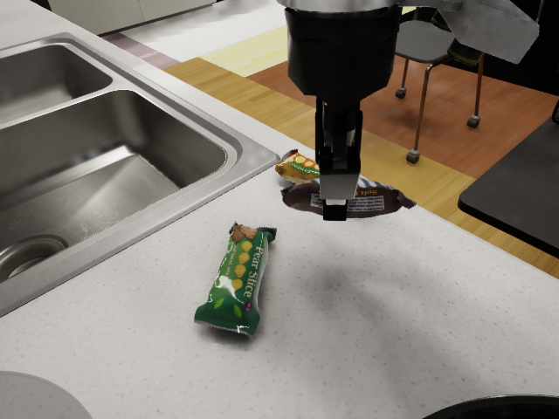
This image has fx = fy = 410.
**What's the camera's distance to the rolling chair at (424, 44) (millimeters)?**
Depth: 1880 mm.

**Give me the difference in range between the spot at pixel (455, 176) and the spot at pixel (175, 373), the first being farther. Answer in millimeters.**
Depth difference is 1558 mm.

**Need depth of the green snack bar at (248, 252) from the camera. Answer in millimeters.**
The depth is 382 mm.

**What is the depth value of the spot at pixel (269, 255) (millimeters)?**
Roughly 412 mm from the viewpoint.

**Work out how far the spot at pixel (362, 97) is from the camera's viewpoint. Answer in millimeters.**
It's roughly 270 mm from the lens.

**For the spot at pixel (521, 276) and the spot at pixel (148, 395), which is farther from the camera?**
The spot at pixel (521, 276) is further.

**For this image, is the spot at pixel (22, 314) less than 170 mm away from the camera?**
no

